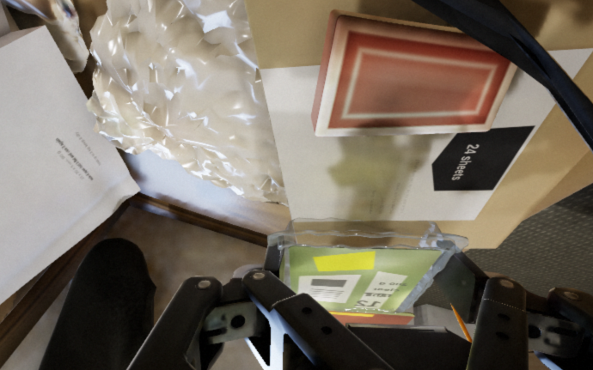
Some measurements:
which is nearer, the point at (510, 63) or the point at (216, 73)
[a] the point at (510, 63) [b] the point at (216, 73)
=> [a] the point at (510, 63)
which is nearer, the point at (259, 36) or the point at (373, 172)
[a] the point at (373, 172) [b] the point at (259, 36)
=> [b] the point at (259, 36)
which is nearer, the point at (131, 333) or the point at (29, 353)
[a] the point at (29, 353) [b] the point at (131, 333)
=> [b] the point at (131, 333)
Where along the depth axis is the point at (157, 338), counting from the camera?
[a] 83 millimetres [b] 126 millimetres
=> [a] 83 millimetres
